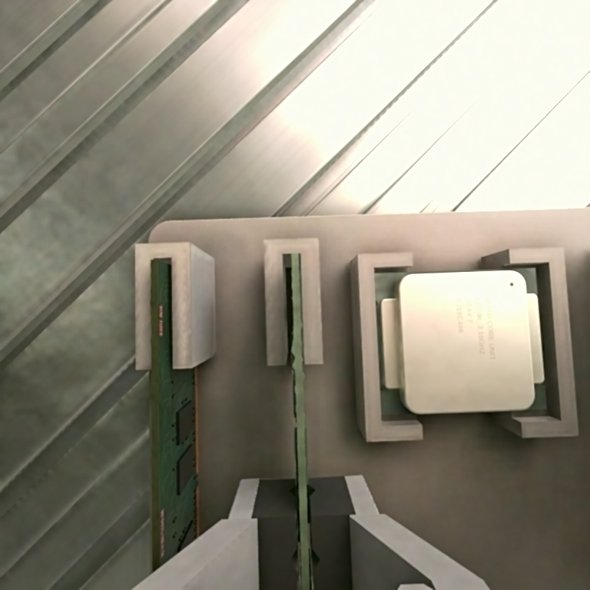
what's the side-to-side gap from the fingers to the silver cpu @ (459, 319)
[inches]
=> Close to 1.9 in right.
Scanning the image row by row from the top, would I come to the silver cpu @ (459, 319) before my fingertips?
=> Yes.
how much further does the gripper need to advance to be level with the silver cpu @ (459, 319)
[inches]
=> About 0.2 in, forward only.
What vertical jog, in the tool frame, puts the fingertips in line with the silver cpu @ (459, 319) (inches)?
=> Approximately 2.0 in up.
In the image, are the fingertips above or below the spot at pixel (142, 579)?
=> The fingertips appear above the spot at pixel (142, 579) in the image.
